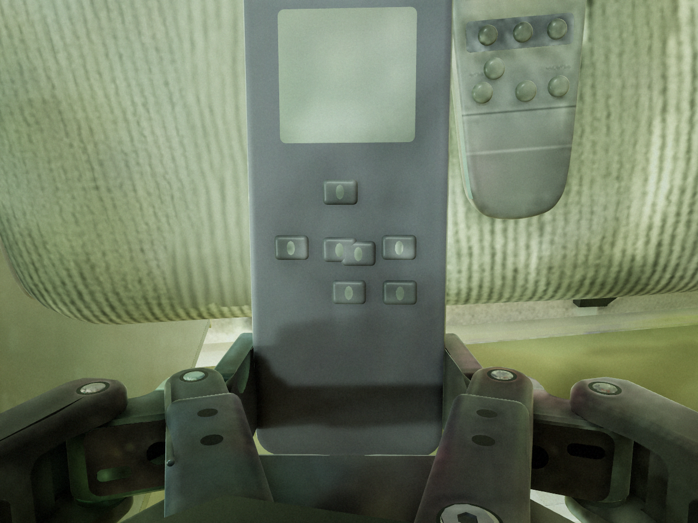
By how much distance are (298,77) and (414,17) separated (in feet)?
0.101

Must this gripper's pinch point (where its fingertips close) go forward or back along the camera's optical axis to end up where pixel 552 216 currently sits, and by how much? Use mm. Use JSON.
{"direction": "forward", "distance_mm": 68}

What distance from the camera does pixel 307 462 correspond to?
0.077 meters

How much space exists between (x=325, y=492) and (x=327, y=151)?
8.2 centimetres

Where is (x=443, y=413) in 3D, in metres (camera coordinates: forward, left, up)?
(0.137, -0.025, -0.040)

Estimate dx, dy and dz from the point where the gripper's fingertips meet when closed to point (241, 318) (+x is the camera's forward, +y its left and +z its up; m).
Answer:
(0.822, 0.203, -0.077)

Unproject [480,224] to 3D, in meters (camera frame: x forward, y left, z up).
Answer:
(0.227, -0.058, 0.016)

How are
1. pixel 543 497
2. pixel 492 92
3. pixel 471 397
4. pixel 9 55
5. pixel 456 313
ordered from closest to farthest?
pixel 471 397, pixel 492 92, pixel 9 55, pixel 543 497, pixel 456 313

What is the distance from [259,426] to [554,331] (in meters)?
0.962

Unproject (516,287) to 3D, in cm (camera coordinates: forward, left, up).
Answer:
(24.8, -8.0, -1.2)

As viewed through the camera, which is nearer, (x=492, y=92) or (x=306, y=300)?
(x=306, y=300)

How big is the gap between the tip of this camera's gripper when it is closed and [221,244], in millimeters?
98

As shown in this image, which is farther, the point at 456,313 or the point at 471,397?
the point at 456,313

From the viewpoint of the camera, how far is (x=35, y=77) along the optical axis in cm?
19.8

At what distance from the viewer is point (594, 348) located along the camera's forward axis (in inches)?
37.39

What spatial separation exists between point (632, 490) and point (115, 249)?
0.686 feet

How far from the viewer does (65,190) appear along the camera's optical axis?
0.709 ft

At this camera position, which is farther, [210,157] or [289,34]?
[210,157]

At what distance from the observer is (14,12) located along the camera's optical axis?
0.624 feet

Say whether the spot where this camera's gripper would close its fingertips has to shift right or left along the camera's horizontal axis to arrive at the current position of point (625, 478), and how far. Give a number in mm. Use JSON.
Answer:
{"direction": "right", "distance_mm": 53}

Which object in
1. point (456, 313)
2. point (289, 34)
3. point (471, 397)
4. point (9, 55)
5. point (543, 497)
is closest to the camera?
point (471, 397)

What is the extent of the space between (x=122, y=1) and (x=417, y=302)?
157 mm

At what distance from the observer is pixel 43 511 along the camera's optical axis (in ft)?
0.314

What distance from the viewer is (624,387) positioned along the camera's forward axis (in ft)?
0.331

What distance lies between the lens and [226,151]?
0.681 ft

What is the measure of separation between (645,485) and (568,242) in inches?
5.75

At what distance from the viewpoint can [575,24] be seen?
169 mm
